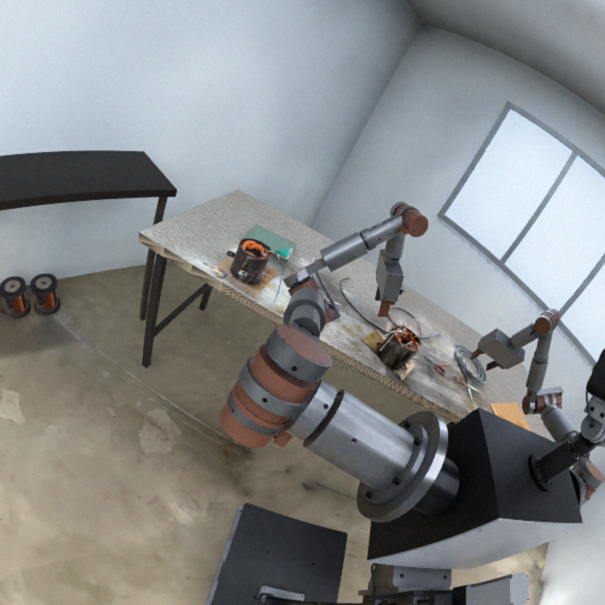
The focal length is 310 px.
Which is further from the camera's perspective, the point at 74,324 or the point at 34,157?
the point at 74,324

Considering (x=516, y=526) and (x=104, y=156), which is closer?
(x=516, y=526)

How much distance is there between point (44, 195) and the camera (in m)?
0.908

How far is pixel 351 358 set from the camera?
1049mm

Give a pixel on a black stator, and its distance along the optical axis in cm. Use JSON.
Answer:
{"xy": [243, 263], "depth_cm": 104.7}

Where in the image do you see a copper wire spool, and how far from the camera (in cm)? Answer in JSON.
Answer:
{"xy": [51, 304], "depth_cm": 151.1}

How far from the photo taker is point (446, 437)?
13.16 inches

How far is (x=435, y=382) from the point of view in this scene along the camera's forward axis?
115.1 centimetres

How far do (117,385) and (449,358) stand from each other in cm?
175.1

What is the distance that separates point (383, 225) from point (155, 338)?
167.7 centimetres

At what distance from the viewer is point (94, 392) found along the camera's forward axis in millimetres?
1375

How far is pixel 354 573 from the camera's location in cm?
119.9

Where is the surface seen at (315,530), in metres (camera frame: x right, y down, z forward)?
(0.057, 0.927, 1.024)

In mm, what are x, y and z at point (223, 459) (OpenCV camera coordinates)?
(-417, 836, 1467)

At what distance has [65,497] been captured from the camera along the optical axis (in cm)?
91.1

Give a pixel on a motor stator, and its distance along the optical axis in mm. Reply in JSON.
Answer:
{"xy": [402, 339], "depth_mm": 1122}

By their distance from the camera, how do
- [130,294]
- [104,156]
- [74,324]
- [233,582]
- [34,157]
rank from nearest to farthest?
[233,582], [34,157], [104,156], [74,324], [130,294]

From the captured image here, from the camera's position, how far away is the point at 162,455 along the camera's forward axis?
132.7cm

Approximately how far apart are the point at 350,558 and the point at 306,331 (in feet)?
5.267

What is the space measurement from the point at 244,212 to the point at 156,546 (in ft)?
5.554
